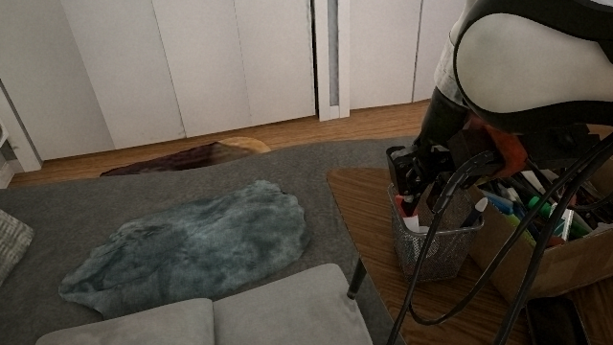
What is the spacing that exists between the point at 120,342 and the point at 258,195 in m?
0.667

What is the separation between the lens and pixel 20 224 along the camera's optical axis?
139.5cm

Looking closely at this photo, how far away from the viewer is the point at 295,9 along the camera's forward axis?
2.369 metres

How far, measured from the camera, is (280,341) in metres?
0.939

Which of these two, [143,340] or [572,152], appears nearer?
[572,152]

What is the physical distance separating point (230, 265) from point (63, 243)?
0.525 metres

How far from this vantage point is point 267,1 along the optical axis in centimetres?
231.7

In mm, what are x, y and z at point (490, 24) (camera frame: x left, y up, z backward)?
(-114, 91, -292)

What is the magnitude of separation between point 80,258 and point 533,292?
1.183 meters

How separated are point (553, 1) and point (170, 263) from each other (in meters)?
1.144

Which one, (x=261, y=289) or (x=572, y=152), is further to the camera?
(x=261, y=289)

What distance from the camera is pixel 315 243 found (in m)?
1.334

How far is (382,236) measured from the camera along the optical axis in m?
0.695

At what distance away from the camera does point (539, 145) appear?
421 mm

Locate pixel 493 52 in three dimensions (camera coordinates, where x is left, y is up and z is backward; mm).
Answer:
(-115, 74, -291)

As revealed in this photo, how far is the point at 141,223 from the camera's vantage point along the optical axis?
138.4 cm

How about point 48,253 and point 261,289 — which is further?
point 48,253
